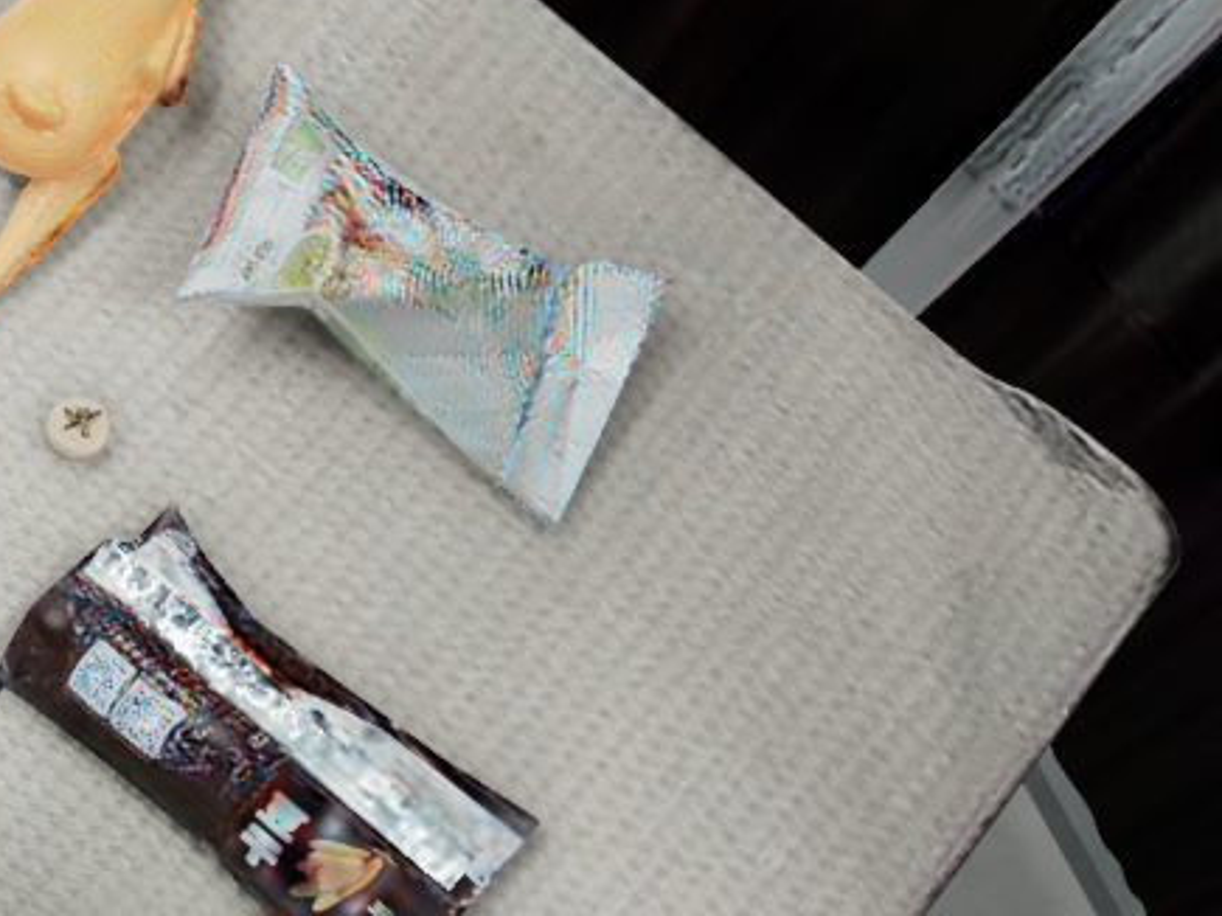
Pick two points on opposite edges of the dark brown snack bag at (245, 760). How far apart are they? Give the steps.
Real size ≈ 8.3 cm
Edges: (185, 830), (323, 671)
Size in the image = √((323 - 185)² + (830 - 671)²) = 211 px
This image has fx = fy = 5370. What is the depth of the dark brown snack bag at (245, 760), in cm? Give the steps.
Distance = focal length · real size / size in the image = 5370 · 8.3 / 211 = 211.2 cm
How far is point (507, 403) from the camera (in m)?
2.145
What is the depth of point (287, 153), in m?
2.124
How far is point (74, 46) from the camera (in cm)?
212.1
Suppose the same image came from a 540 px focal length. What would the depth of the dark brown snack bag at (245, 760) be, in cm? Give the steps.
Distance = focal length · real size / size in the image = 540 · 8.3 / 211 = 21.2 cm
